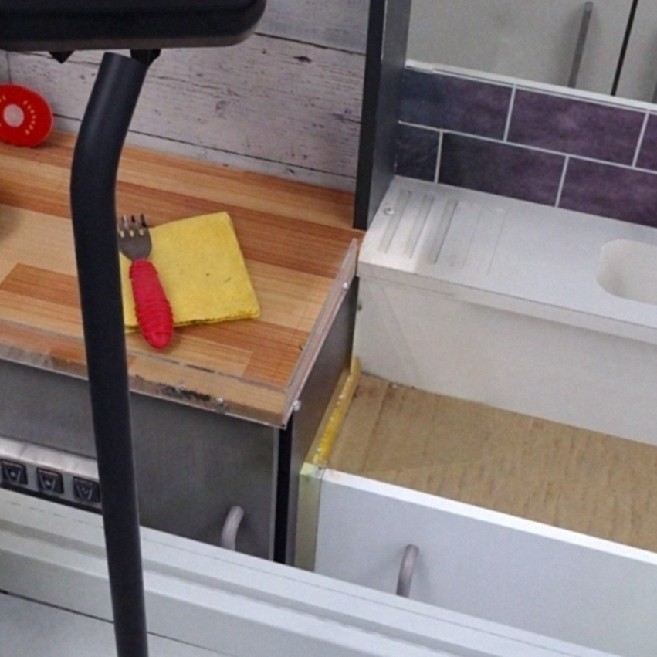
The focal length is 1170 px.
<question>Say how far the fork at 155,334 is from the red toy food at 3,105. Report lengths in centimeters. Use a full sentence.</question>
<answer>The real-world distance between the fork at 155,334 and the red toy food at 3,105 is approximately 29.0 cm.</answer>
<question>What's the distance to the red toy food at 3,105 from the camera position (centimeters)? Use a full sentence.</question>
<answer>The red toy food at 3,105 sits 92.7 cm from the camera.</answer>
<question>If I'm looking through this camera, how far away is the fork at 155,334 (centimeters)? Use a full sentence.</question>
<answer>Measured from the camera, the fork at 155,334 is 75.7 cm away.</answer>
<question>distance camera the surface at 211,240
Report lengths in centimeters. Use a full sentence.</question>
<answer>As far as I can tell, the surface at 211,240 is 84.7 cm from the camera.</answer>
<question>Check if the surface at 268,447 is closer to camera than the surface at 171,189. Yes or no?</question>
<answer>yes</answer>
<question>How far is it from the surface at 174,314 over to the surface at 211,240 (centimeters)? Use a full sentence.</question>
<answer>In the real scene, the surface at 174,314 and the surface at 211,240 are separated by 8.8 cm, point to point.</answer>
